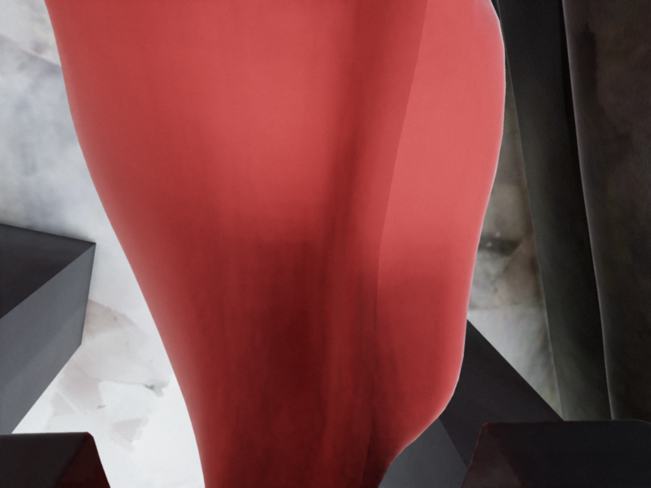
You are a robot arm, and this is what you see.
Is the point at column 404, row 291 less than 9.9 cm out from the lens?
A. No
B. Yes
B
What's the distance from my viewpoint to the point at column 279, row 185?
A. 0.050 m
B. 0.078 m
B
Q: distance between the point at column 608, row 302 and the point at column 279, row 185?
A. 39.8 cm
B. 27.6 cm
A
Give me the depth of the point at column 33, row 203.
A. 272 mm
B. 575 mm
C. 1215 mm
B
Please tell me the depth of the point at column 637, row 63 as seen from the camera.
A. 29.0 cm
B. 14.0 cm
A
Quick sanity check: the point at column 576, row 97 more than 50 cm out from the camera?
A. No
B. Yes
A
